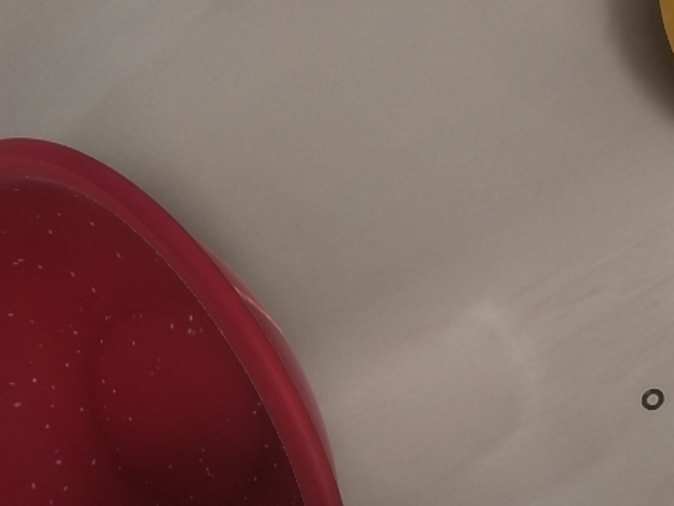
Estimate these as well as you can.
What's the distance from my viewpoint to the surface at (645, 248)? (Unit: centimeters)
16.1 centimetres.
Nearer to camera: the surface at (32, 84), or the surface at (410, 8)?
The surface at (410, 8).
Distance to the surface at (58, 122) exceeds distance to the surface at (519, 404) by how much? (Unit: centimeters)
4.3 centimetres.
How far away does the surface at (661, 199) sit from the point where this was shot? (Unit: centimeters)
15.8 centimetres.
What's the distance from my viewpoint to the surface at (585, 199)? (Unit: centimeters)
16.5 centimetres.
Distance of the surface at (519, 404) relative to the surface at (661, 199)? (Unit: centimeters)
7.5 centimetres.
